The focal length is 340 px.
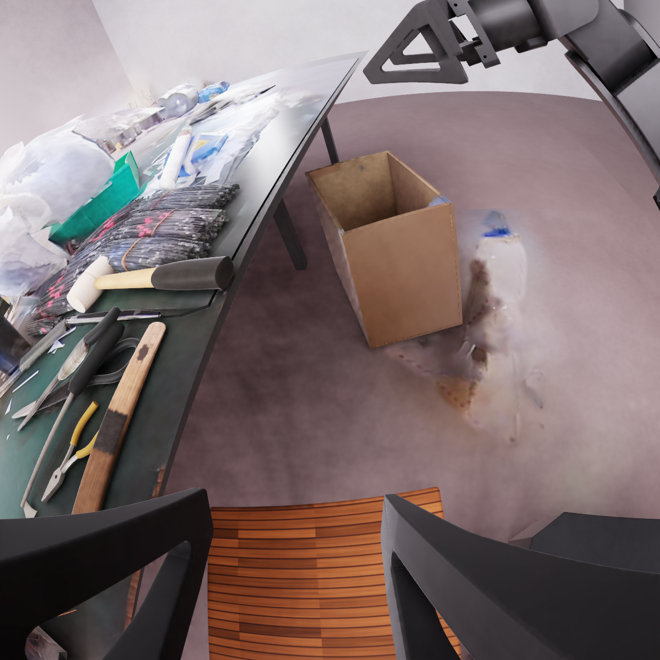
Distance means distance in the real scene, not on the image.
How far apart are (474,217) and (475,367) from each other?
847 millimetres

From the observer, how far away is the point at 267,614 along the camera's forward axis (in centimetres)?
36.6

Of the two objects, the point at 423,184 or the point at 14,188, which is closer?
the point at 14,188

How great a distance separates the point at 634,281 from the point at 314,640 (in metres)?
1.64

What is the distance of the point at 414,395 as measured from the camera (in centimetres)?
102.7

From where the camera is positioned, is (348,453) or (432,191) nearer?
(432,191)

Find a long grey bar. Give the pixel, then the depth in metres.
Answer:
(59, 332), 0.390 metres

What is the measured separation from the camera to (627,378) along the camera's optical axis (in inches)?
32.31

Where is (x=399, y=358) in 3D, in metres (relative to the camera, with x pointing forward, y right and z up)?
(1.123, 0.237, -0.096)

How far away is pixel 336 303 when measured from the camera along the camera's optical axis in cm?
134.9

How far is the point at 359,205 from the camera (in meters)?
1.24

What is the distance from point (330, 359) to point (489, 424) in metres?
0.58

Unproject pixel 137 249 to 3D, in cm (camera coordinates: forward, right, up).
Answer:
(40.0, -26.4, 11.1)

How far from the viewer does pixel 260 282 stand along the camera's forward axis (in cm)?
155.3

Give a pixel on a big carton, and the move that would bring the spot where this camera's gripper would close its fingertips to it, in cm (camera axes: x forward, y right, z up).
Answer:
(377, 242), offset (77.9, 13.3, 27.5)

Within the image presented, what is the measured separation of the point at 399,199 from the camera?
1196 mm

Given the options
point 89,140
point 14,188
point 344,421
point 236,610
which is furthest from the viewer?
point 344,421

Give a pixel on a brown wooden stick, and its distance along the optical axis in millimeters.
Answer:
(96, 463), 232 millimeters

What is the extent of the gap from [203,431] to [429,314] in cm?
89.7

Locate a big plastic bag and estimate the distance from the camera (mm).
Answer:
(46, 177), 452 mm

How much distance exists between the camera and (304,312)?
1.36 m

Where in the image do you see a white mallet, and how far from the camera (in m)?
(207, 268), 0.327 m
